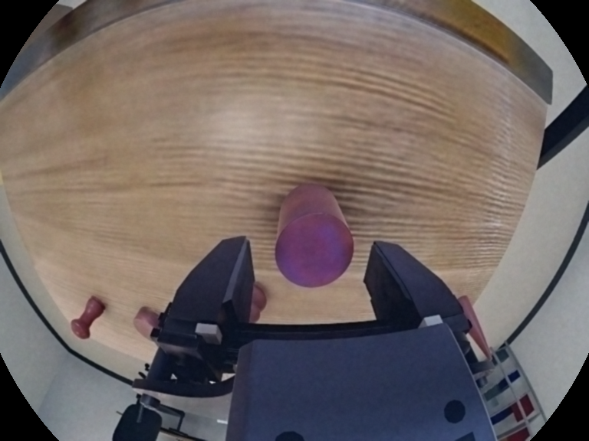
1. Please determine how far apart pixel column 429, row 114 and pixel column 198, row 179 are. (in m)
~0.142 metres
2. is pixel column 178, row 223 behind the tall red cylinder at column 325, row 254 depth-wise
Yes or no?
yes
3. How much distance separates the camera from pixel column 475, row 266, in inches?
About 6.2 inches from the camera.
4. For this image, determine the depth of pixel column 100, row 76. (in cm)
Looks like 8.5 centimetres.
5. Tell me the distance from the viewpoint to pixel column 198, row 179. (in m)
I'd say 0.122 metres.
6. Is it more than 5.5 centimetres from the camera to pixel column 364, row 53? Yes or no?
yes
